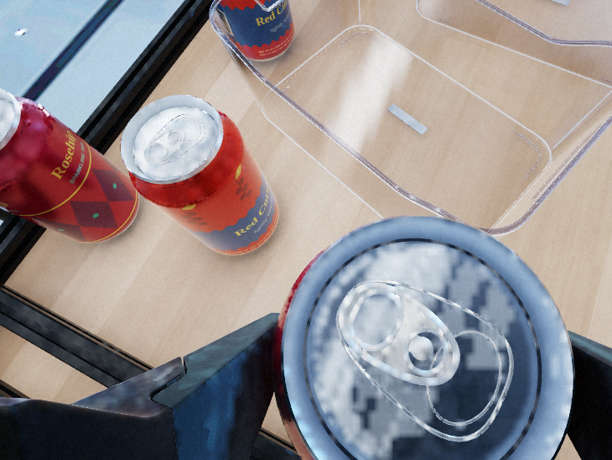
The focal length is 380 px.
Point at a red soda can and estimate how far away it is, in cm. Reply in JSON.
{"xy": [233, 204], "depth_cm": 22.4}
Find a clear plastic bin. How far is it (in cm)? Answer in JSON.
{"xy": [441, 55], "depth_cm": 33.9}
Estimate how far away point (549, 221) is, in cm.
29.8
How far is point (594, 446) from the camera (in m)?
0.08
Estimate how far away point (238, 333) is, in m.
0.09
